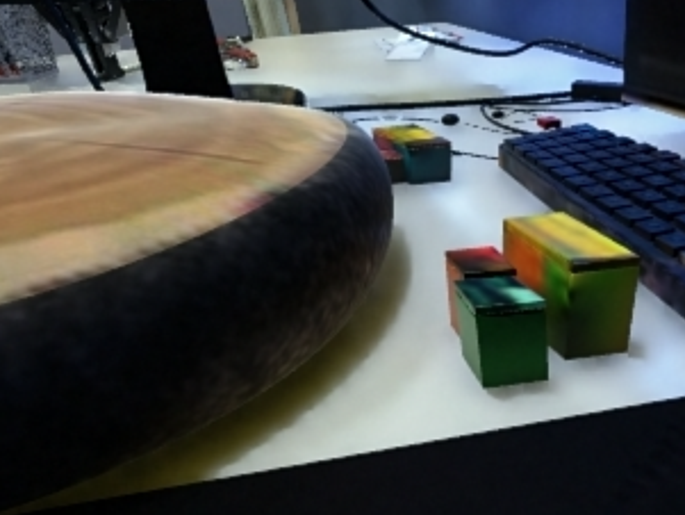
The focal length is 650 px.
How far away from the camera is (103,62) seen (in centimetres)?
88.3

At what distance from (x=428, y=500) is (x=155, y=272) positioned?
0.341ft

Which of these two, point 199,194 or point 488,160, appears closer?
point 199,194

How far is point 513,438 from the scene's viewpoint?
0.200 m

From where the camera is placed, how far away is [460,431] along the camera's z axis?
210 mm

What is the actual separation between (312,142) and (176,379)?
137mm

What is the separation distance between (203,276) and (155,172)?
0.244 feet

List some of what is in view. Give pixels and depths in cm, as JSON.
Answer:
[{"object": "wood slice", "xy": [117, 288], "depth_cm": 20.1}, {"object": "block", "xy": [508, 311], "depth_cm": 21.4}, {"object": "black cables", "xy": [590, 90], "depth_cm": 60.1}]

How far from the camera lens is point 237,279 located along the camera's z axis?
216mm

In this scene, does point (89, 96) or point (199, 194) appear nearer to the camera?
point (199, 194)

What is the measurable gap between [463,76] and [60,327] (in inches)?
25.92

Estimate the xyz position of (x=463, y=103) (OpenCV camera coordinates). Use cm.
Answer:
(11.9, -14.4, 63.1)

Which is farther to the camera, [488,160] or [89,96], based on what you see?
[488,160]

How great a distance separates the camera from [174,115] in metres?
0.371

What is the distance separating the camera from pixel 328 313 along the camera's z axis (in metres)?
0.248

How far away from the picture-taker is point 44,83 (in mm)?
924

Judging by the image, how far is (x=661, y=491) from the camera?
16.8 centimetres

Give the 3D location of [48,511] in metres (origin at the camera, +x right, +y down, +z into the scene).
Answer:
(-0.084, 0.076, 0.206)
